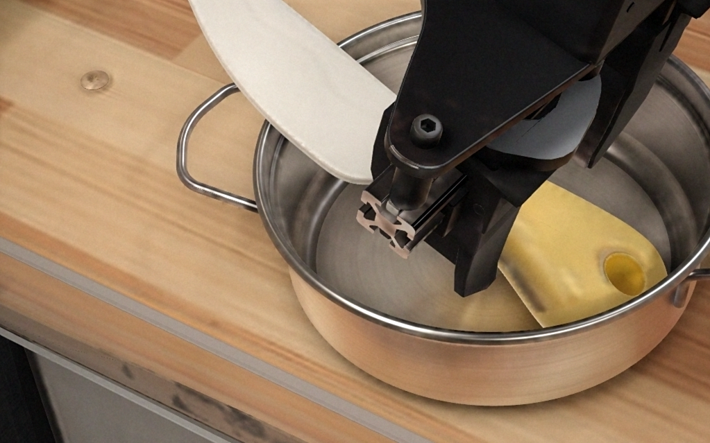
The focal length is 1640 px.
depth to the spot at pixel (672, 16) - 12.1 inches
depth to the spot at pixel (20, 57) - 16.1 inches
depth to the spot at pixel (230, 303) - 13.7 inches
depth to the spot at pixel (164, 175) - 14.8 inches
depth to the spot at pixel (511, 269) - 12.8 inches
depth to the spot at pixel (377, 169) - 11.6 inches
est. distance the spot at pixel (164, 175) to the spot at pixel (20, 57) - 2.3 inches
